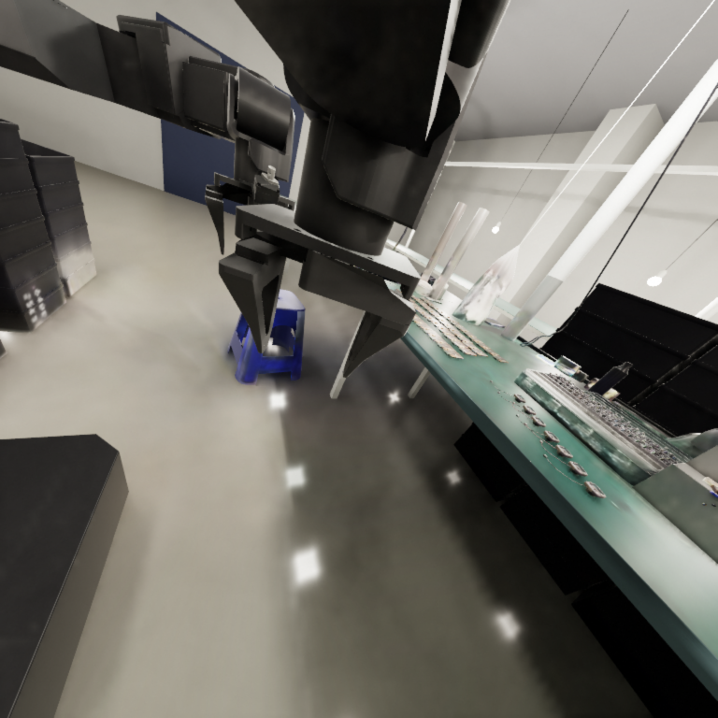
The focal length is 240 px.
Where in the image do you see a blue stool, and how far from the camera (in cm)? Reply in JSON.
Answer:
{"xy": [250, 368], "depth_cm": 127.0}

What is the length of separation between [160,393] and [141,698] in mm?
923

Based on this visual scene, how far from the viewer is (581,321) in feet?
3.377

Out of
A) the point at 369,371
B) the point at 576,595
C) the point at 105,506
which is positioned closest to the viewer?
the point at 105,506

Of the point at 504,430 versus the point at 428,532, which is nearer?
the point at 504,430

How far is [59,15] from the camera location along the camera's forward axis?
307mm

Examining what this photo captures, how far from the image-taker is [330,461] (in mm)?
1114

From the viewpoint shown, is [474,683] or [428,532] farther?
[428,532]

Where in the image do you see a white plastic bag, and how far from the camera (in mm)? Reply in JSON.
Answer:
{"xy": [502, 276], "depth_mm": 980}

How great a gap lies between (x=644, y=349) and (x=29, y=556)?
1762 millimetres

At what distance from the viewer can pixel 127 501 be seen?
743 mm

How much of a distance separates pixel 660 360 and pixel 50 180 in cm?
271.4

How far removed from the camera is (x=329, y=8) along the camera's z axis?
38mm

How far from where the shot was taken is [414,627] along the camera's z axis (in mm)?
748

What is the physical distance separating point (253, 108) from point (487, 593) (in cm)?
147.7

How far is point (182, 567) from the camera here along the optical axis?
67.4cm

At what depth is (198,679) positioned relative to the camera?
1.781 ft

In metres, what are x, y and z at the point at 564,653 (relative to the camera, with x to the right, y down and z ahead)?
(0.727, 1.042, 0.838)

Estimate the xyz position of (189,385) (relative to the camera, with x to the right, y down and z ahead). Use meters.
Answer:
(-0.837, 0.131, 1.168)
